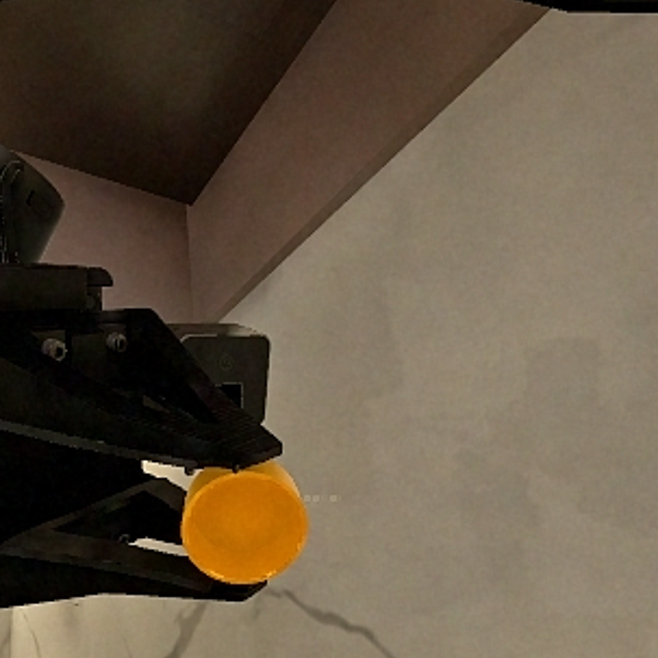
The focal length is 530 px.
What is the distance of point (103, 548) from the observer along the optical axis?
0.390 ft

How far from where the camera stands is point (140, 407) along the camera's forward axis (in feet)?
0.383

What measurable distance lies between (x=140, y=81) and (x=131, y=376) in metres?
0.405

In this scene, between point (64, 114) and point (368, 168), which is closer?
point (368, 168)

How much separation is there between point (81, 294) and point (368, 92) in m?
0.309

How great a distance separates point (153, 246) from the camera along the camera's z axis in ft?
1.929

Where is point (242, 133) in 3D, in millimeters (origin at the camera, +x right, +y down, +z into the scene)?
(-93, -174, 554)

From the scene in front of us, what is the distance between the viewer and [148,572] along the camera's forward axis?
4.43 inches

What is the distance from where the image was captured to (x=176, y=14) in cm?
44.3

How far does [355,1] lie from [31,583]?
0.450m

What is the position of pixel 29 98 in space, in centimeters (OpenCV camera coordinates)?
(-26.1, -18.4, 46.8)

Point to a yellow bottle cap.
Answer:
[244,537]

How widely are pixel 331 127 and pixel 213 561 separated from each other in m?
0.382

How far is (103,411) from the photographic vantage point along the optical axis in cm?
11.0

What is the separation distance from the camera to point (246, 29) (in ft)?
1.523

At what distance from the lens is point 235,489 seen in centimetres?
12.1
